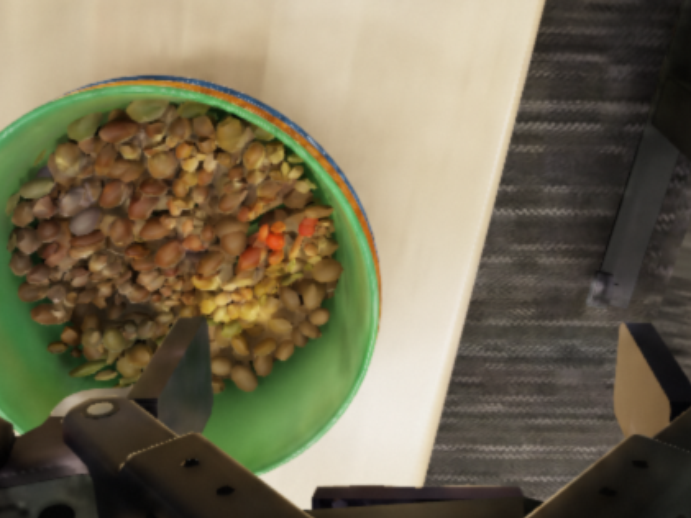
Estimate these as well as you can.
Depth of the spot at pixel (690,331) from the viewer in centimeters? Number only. 137.7
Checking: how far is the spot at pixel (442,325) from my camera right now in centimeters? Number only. 32.3
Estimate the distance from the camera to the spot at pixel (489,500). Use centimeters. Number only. 12.9
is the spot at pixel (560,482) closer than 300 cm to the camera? yes
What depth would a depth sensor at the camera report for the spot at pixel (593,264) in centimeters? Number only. 134.9
